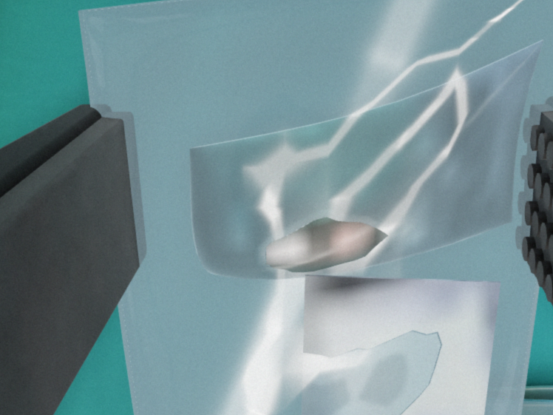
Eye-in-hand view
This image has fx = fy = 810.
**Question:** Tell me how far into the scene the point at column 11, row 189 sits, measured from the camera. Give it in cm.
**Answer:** ~7.3 cm

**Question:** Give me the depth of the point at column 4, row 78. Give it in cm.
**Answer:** ~13.2 cm

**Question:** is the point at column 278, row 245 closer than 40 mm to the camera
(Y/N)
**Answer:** N

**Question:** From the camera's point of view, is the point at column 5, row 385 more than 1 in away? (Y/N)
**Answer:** Y

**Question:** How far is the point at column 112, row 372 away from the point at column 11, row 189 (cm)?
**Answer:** ~8.2 cm

